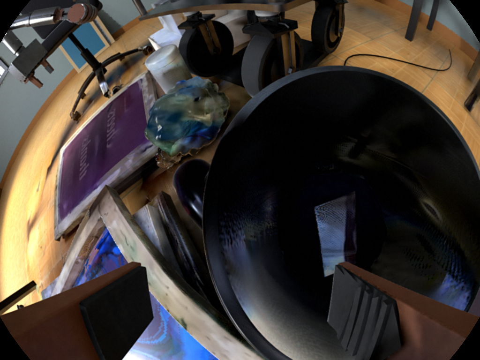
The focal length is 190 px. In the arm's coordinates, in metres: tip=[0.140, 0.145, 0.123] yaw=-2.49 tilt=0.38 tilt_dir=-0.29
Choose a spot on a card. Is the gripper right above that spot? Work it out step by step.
Card: pixel (333, 244)
Going straight down, the gripper lands at: (267, 275)
Error right in the image ≈ 0.065 m
Error up in the image ≈ 0.024 m
Image right, in the arm's axes = (cos(yaw), sin(yaw)) = (cos(-2.49), sin(-2.49)) = (-0.795, -0.606)
Image up, in the arm's axes = (-sin(yaw), cos(yaw)) = (0.606, -0.795)
Move = error right · image right + error up · image up = 0.065 · (-0.795, -0.606) + 0.024 · (0.606, -0.795) = (-0.037, -0.058) m
Target = tip + move = (0.140, 0.145) + (-0.037, -0.058) = (0.103, 0.087) m
Distance to move = √((-0.037)² + (-0.058)²) = 0.069 m
Lined up (within 0.02 m)? 0.069 ≥ 0.02, so no
